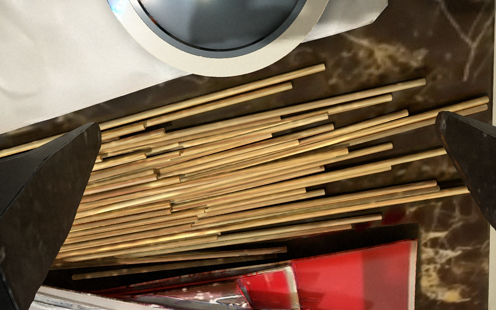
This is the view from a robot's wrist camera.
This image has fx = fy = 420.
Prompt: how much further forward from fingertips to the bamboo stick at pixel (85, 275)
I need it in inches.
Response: 2.7 in

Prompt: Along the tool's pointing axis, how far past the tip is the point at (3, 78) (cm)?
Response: 6.1 cm

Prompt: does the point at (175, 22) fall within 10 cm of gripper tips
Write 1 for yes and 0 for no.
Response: 1

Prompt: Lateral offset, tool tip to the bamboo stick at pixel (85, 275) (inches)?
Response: 4.2 in to the left

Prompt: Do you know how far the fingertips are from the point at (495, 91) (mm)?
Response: 141 mm

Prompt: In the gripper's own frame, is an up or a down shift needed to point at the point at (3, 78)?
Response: Down

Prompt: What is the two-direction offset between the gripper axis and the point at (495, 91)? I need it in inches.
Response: 4.7 in to the right; 0.9 in down

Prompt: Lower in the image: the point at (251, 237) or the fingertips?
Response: The point at (251, 237)

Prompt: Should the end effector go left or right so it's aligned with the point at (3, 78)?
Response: Left

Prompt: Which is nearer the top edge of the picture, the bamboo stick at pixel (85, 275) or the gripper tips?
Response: The gripper tips

